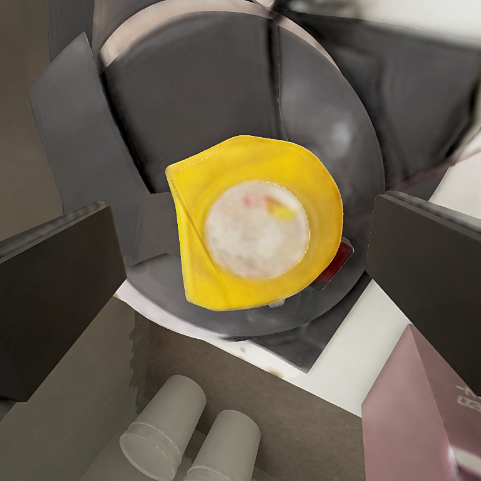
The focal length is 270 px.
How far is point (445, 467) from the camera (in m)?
0.105
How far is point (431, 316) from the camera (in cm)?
6.3
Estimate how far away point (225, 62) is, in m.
0.142
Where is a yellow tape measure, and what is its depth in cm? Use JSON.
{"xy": [275, 245], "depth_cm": 12.6}
